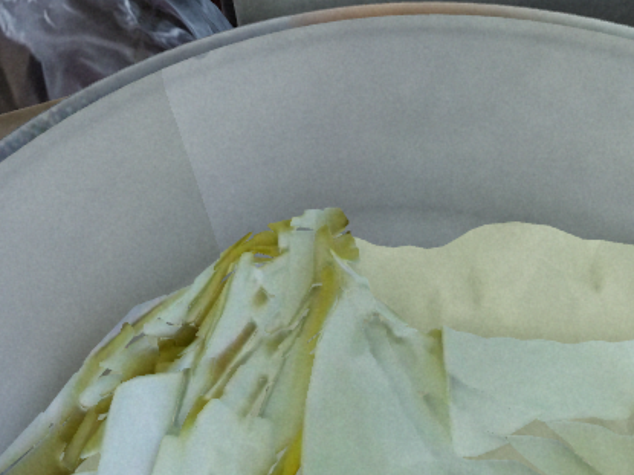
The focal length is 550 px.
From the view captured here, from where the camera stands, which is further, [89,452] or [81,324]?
[81,324]

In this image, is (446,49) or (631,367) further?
(446,49)

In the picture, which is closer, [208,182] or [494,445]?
[494,445]

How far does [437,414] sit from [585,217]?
21.3 cm

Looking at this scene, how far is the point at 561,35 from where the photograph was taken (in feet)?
1.106

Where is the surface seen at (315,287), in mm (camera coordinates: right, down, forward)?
(-1, 30, 339)

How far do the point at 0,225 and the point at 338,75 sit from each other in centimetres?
21.9

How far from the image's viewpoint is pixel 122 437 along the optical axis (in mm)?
291

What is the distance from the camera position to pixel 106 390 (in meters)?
0.308

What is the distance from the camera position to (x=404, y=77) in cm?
37.0

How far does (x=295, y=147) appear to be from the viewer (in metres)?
0.395

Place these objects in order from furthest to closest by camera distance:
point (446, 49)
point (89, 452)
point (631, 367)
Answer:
point (446, 49) > point (631, 367) > point (89, 452)

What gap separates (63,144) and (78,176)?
0.90 inches

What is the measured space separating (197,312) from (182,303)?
0.013 metres

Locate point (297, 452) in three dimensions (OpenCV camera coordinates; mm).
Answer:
(-10, 106, 279)

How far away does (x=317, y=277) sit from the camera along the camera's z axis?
0.340 m

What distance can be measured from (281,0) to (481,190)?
0.211m

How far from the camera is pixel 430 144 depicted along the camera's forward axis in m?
0.413

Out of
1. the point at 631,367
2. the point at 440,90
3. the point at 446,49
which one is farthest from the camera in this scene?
the point at 440,90

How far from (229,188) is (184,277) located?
0.269ft

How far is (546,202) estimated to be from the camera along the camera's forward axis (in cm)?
43.2

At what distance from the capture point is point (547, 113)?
1.245 feet

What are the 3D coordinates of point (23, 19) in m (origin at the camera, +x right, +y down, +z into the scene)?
(-0.221, -0.165, 0.407)
